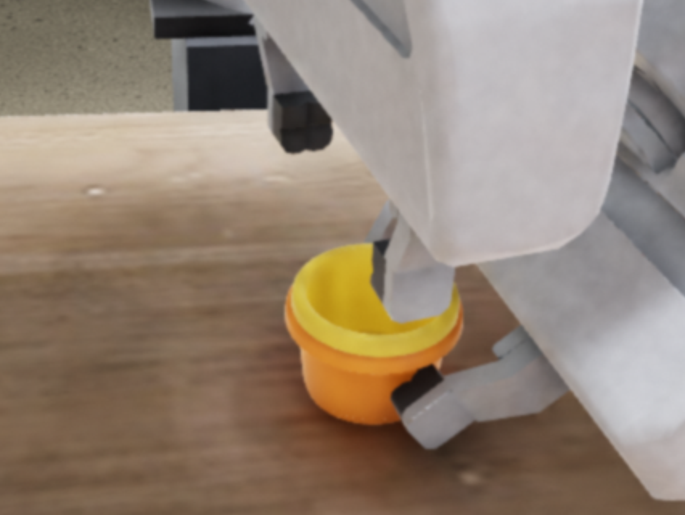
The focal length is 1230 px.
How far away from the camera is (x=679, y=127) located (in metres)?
0.359

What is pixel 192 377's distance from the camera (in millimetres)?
404

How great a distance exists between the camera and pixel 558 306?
1.147 ft

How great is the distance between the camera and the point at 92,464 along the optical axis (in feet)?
1.214

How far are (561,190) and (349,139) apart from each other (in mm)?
67

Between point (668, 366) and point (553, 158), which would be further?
point (668, 366)

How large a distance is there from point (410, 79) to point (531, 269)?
0.118 m

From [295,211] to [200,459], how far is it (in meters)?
0.141

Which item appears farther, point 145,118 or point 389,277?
point 145,118

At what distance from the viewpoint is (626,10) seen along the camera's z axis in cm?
24.4

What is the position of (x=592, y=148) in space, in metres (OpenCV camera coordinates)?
(0.052, -0.023, 0.254)

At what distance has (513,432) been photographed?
39.0 cm

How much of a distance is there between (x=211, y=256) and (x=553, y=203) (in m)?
0.223

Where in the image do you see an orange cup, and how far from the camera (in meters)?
(364, 379), 0.373 meters

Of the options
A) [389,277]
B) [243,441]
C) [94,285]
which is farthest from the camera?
[94,285]

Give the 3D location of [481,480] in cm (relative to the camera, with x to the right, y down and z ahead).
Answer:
(4.2, 6.7, 37.2)

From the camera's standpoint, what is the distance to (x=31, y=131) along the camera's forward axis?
0.529m

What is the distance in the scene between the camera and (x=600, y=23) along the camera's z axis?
9.55 inches
